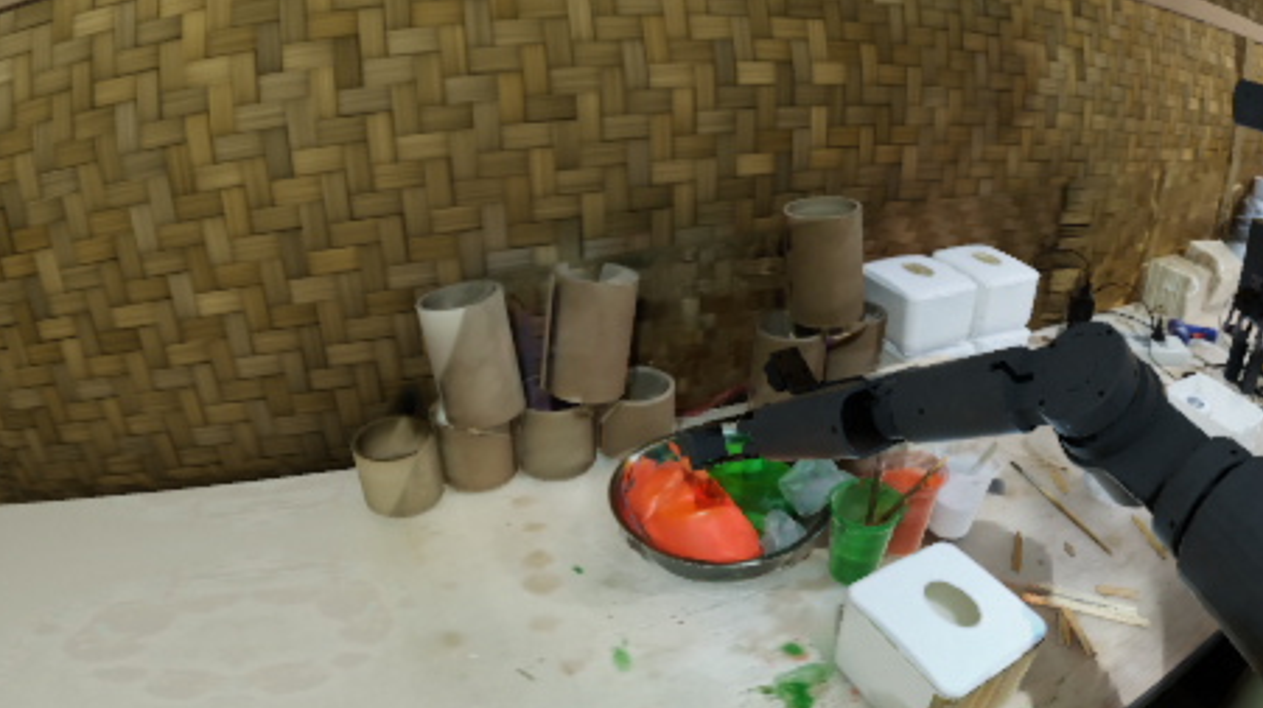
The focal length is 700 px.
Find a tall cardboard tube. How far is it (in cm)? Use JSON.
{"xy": [460, 376], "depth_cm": 68.1}
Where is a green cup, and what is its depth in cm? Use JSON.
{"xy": [855, 544], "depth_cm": 55.3}
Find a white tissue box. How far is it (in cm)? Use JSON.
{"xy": [875, 673], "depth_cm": 44.5}
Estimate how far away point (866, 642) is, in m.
0.452
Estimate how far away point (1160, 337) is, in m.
0.903
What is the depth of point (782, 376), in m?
0.482
